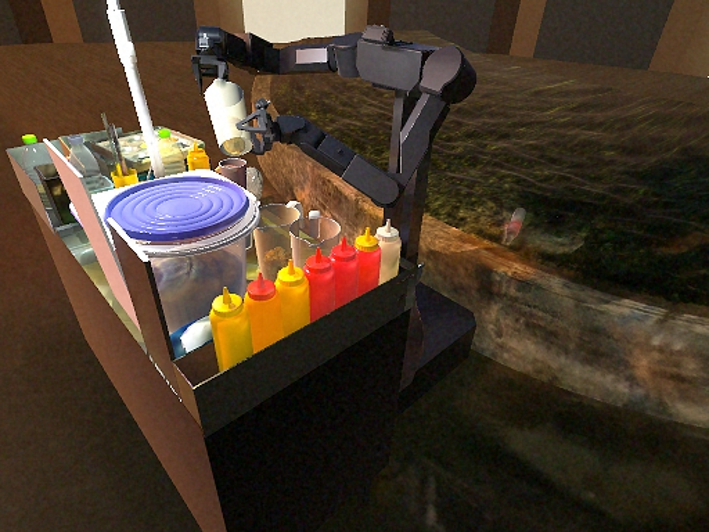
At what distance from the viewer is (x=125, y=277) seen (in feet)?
2.417

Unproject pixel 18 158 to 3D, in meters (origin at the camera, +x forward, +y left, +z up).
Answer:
(1.345, 1.040, 0.332)

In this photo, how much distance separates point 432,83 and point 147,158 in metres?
0.843

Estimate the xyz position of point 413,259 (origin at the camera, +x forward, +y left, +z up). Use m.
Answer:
(1.778, -0.241, 0.026)

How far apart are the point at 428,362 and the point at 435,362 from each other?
2.59 inches

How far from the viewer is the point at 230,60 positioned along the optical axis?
4.692ft

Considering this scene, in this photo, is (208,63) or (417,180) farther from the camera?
(417,180)

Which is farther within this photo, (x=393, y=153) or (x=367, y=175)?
(x=393, y=153)

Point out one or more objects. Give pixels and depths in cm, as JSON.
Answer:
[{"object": "purple lid", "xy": [171, 208], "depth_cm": 82.3}, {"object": "upright rectangular panel", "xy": [135, 277], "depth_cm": 67.2}, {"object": "board", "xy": [67, 166], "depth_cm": 67.8}]

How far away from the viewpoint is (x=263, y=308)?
69.9 centimetres

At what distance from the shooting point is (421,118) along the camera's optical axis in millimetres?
1214

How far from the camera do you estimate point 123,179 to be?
1141 mm

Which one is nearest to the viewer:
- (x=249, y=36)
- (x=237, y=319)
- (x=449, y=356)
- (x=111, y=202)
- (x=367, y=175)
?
(x=237, y=319)

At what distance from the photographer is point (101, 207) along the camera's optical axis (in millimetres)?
1049

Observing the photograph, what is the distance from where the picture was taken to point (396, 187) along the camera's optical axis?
123.5cm

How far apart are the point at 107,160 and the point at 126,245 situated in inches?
36.08

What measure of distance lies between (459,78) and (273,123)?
1.696ft

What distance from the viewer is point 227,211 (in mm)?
822
